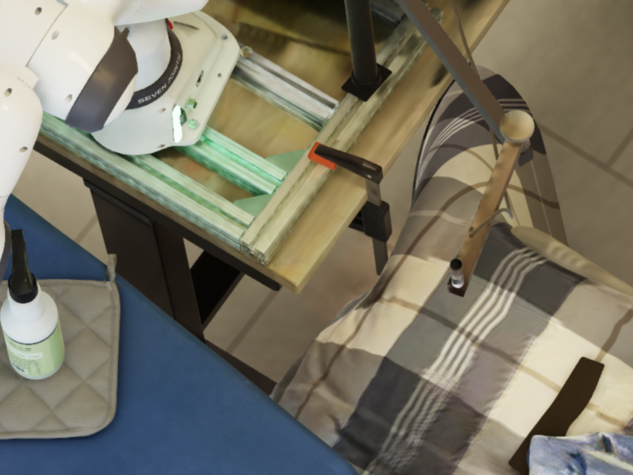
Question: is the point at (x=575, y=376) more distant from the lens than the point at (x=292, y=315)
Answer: no

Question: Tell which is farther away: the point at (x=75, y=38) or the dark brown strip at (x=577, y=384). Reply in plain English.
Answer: The dark brown strip at (x=577, y=384) is farther.

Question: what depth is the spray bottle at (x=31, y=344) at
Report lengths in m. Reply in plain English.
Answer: Its depth is about 3.36 m.

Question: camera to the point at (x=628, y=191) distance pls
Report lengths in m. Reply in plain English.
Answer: Maybe 4.52 m.

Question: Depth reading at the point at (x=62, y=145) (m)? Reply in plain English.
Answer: About 3.71 m.

